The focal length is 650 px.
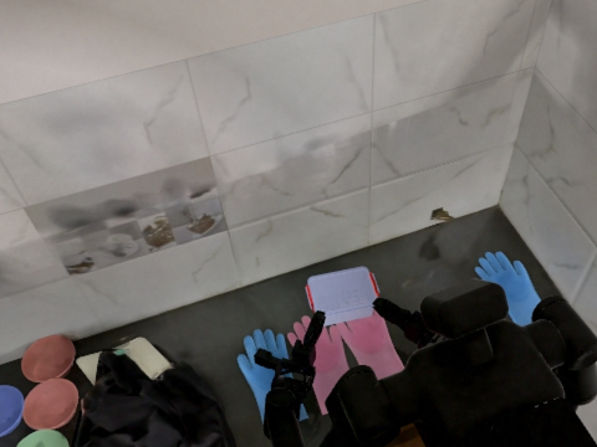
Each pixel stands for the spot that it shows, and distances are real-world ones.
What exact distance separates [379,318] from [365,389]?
2.569ft

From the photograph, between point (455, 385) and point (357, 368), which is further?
point (357, 368)

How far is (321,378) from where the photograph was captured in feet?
6.296

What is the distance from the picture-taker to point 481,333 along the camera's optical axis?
1.237 meters

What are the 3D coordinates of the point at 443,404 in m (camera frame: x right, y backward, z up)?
(0.268, -1.189, -0.334)

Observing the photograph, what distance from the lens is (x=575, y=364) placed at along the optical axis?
4.203 feet

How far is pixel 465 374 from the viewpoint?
1.221 m

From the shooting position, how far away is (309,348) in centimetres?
180.2

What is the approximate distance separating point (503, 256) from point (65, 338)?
4.635ft

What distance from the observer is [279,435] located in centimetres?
157.4

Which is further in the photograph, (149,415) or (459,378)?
(149,415)

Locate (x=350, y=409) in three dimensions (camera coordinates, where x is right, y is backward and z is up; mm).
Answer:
(99, -1246, -358)

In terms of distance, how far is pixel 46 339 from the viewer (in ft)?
6.583

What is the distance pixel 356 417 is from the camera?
1.227 m

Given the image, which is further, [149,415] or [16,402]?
[16,402]

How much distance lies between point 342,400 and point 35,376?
111.5 cm

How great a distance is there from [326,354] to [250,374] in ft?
0.765
